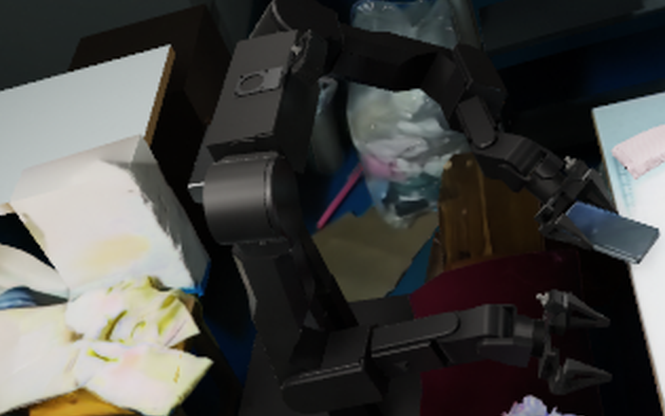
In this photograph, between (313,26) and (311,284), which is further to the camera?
(313,26)

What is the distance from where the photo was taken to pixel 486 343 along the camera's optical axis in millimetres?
1516

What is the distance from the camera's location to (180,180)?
9.731 feet

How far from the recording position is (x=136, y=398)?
6.942ft

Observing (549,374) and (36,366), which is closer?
(549,374)

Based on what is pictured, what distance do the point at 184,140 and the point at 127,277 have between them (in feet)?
2.074

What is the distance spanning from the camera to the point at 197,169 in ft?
5.462

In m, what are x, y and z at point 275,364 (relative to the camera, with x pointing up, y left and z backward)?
(-0.247, 0.090, -1.633)

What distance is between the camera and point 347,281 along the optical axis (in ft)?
9.269

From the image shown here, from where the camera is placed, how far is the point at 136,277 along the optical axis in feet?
7.679

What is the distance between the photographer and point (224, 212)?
1419 mm

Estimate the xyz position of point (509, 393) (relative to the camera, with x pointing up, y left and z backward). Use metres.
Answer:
(-0.335, -0.321, -1.848)

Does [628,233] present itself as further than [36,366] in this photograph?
No

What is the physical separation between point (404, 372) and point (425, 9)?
1222 millimetres

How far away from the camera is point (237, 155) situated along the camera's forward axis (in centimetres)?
149.9

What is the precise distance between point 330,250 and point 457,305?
940 mm

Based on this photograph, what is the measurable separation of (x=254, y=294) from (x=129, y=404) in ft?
2.289

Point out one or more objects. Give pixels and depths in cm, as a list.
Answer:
- pale crumpled cloth [89, 351]: 218.9 cm
- dark phone [609, 227]: 164.3 cm
